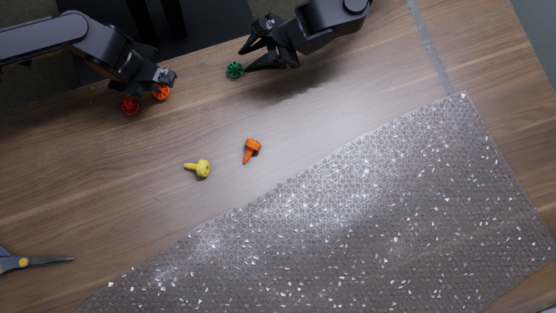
depth from camera for the scissors at (6, 261)
(A) 1072 millimeters
(B) 2047 millimeters
(C) 3907 millimeters
(D) 562 millimeters
(A) 1072 millimeters
If I'm looking through this camera, how far away is the orange toy at (252, 147)?
(A) 2154 millimeters
(B) 7814 millimeters
(C) 1131 millimeters
(D) 4102 millimeters
(C) 1131 millimeters
The spot at pixel (487, 123) or the spot at pixel (17, 85), farther from camera?
(A) the spot at pixel (17, 85)
(B) the spot at pixel (487, 123)
(A) the spot at pixel (17, 85)
Depth reading at the yellow toy at (201, 166)?
(A) 540 millimeters
(B) 4739 millimeters
(C) 1113 millimeters
(D) 2297 millimeters
(C) 1113 millimeters
What depth does the camera see the spot at pixel (457, 32) at?
(A) 1252 millimeters
(B) 667 millimeters
(A) 1252 millimeters
Camera-to-spot at pixel (51, 270) range?
(A) 575 millimeters
(B) 1084 millimeters
(C) 2043 millimeters
(D) 3852 millimeters
(B) 1084 millimeters
